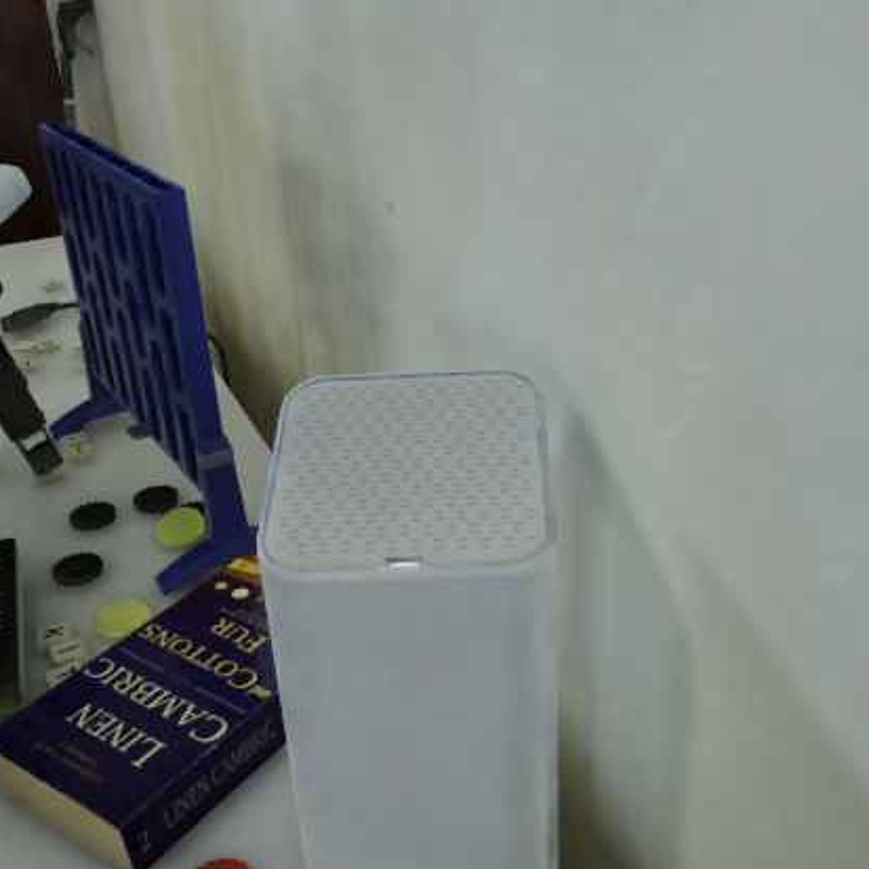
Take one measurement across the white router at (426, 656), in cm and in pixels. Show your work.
Real span ≈ 10.0 cm
Opposite edges: (273, 659), (557, 654)
Span in pixels = √((557 − 273)² + (659 − 654)²) = 284 px
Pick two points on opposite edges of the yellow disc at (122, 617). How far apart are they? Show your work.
Real span ≈ 3.2 cm
Opposite edges: (96, 626), (149, 609)
Span in pixels = √((149 − 96)² + (626 − 609)²) = 56 px
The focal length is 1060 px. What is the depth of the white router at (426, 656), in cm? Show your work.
Depth = focal length × real span ÷ span in pixels = 1060 × 10.0 ÷ 284 = 37.3 cm
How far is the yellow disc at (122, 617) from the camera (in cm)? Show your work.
Depth = focal length × real span ÷ span in pixels = 1060 × 3.2 ÷ 56 = 60.6 cm
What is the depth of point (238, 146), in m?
1.007
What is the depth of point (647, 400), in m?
0.384
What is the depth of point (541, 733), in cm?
38.5
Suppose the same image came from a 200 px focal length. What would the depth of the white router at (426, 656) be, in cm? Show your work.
Depth = focal length × real span ÷ span in pixels = 200 × 10.0 ÷ 284 = 7.0 cm
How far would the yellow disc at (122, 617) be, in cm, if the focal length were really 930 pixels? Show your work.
Depth = focal length × real span ÷ span in pixels = 930 × 3.2 ÷ 56 = 53.1 cm
